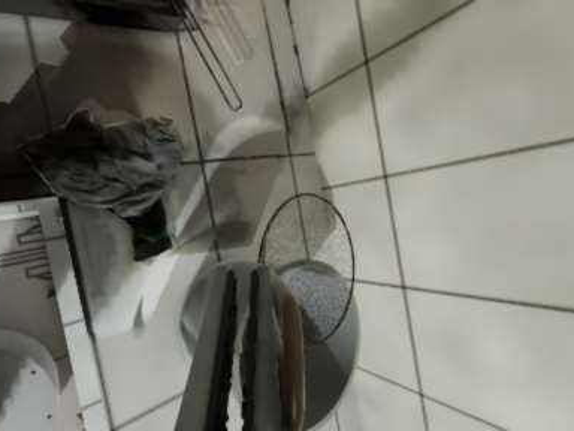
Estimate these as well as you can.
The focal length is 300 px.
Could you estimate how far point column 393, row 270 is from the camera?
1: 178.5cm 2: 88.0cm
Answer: 2
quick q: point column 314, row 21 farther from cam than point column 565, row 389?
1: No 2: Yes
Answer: 2
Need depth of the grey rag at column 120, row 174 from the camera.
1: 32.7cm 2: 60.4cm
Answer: 2
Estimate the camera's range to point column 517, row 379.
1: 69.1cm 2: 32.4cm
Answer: 1
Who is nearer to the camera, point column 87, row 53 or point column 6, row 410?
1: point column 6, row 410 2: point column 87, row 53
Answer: 2
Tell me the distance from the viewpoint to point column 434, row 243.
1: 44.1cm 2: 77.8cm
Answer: 2
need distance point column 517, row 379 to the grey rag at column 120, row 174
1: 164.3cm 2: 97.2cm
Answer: 2
